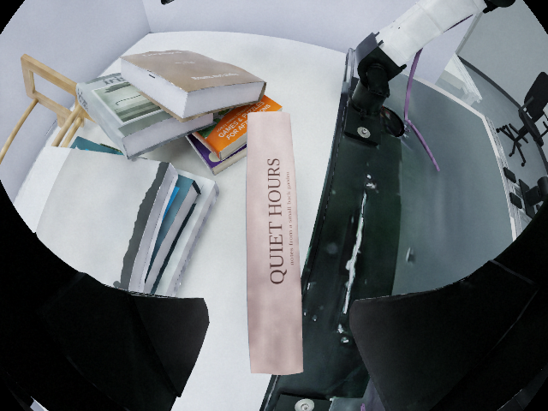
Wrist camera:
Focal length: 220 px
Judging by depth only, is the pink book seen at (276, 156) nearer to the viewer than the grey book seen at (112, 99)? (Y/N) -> Y
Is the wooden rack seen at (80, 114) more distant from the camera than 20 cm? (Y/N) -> Y
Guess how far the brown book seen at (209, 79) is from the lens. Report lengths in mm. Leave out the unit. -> 242
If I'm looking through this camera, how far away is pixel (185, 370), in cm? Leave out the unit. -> 6
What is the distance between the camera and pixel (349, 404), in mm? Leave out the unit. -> 211
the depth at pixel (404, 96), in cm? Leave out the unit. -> 46
